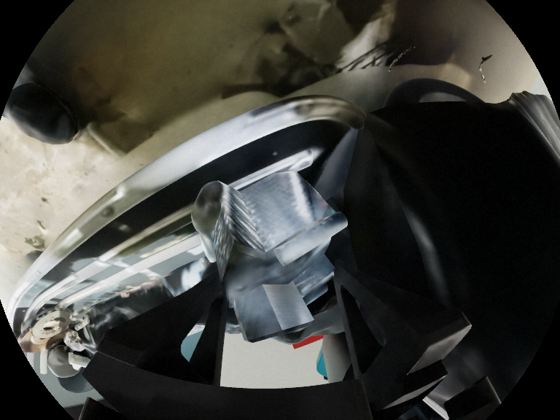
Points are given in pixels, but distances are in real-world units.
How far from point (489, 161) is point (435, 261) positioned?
6.6 centimetres

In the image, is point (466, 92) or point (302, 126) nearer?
point (302, 126)

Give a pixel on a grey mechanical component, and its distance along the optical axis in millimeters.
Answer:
[256, 230], 86 millimeters

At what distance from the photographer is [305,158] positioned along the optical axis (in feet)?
0.452

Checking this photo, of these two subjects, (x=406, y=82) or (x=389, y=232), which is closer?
(x=389, y=232)

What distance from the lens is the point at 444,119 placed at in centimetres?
8.9

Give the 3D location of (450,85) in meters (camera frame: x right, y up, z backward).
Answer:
(0.465, 0.338, -0.334)

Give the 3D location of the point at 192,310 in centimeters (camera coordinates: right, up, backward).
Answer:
(-3.2, -3.7, -6.3)

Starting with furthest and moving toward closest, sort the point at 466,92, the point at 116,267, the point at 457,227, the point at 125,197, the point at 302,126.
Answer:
the point at 466,92
the point at 116,267
the point at 302,126
the point at 125,197
the point at 457,227

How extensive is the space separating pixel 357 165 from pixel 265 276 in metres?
0.118

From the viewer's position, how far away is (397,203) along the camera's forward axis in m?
0.090

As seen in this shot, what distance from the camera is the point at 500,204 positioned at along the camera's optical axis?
5.5 cm

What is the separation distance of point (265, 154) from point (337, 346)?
0.697 feet

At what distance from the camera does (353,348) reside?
0.076 metres

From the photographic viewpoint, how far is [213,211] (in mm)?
87

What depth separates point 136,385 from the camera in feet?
0.082

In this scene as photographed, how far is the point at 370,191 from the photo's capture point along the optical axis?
12.7 cm

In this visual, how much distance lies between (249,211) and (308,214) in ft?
0.092
